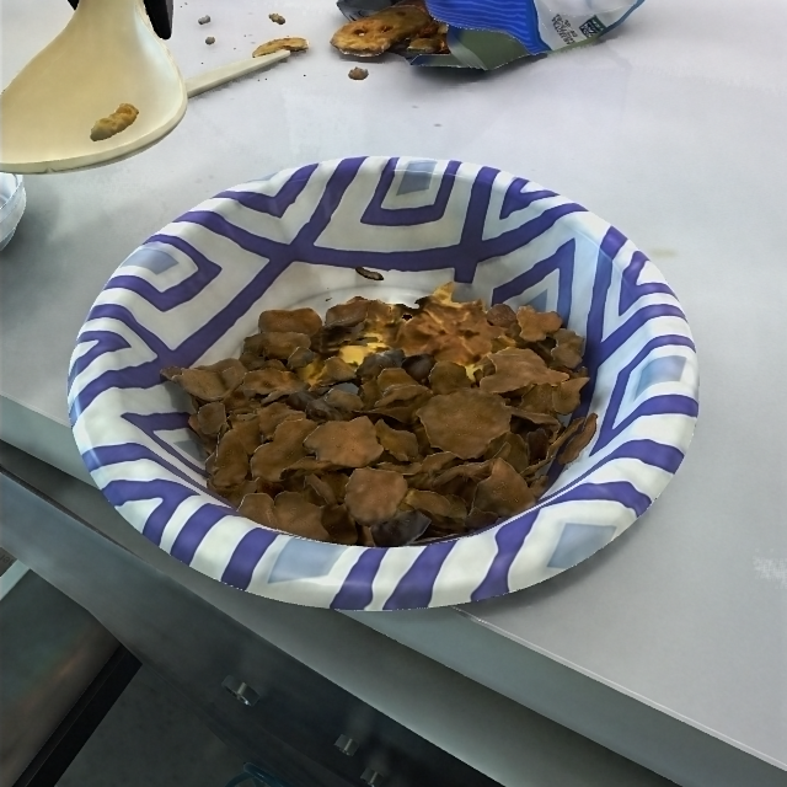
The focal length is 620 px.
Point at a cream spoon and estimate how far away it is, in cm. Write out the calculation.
Position in the image: (134, 80)
Endpoints: (6, 87), (185, 87)
Size in the image = 185 - 6 = 179 px
Actual size ≈ 3.4 cm
Distance from the camera = focal length · actual size / size in the image = 620 · 3.4 / 179 = 11.8 cm
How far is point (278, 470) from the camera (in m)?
0.142
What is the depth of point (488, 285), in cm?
20.1
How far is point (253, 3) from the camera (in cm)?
40.8
